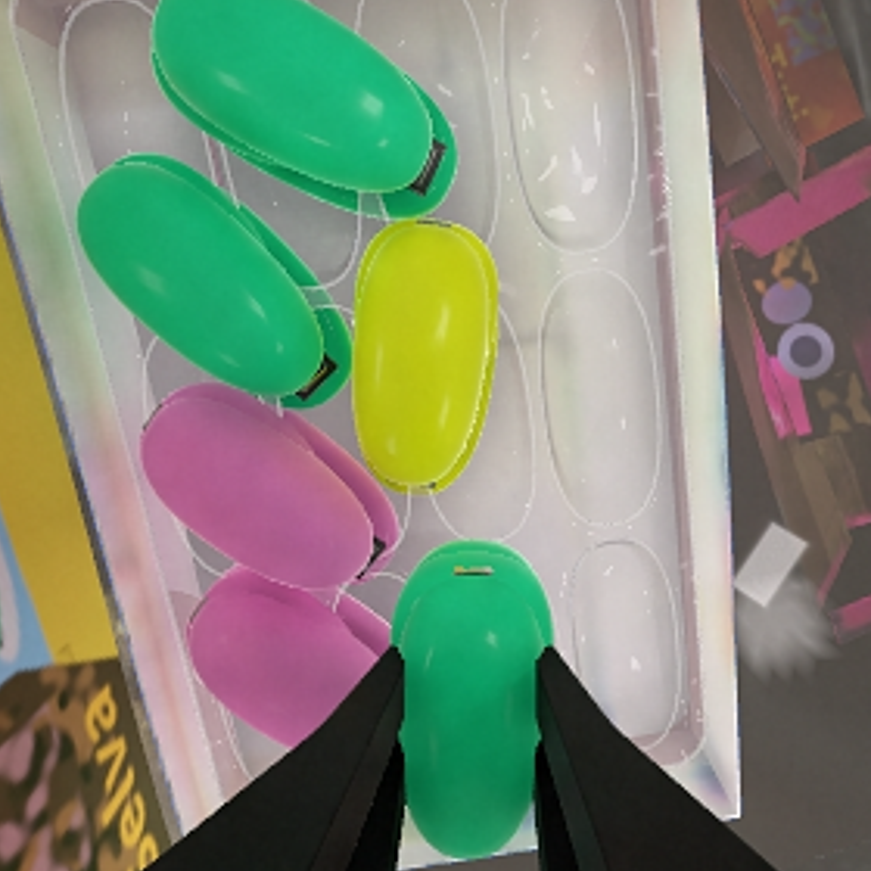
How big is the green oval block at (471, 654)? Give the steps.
Actual size: about 5.4 cm
Edges: (471, 538), (471, 857)
Size in the image = 857 - 538 = 319 px
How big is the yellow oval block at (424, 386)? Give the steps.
Actual size: about 5.3 cm
Edges: (424, 217), (424, 484)
Size in the image = 484 - 217 = 267 px
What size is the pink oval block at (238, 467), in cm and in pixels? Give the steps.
Actual size: about 5.2 cm
Edges: (158, 407), (366, 563)
Size in the image = sqrt((366 - 158)^2 + (563 - 407)^2) = 260 px
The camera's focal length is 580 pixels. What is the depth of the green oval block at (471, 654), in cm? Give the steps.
Distance = focal length * actual size / size in the image = 580 * 5.4 / 319 = 9.8 cm
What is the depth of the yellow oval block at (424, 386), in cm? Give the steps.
Distance = focal length * actual size / size in the image = 580 * 5.3 / 267 = 11.5 cm
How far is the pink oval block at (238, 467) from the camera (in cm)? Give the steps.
Distance = focal length * actual size / size in the image = 580 * 5.2 / 260 = 11.6 cm
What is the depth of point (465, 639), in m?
0.093
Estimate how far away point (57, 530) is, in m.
0.105
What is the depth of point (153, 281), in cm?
10.5
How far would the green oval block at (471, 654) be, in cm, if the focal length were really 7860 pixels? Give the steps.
Distance = focal length * actual size / size in the image = 7860 * 5.4 / 319 = 133.1 cm
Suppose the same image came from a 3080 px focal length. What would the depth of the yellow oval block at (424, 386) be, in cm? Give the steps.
Distance = focal length * actual size / size in the image = 3080 * 5.3 / 267 = 61.1 cm
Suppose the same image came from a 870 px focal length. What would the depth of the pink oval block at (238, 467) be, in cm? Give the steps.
Distance = focal length * actual size / size in the image = 870 * 5.2 / 260 = 17.4 cm
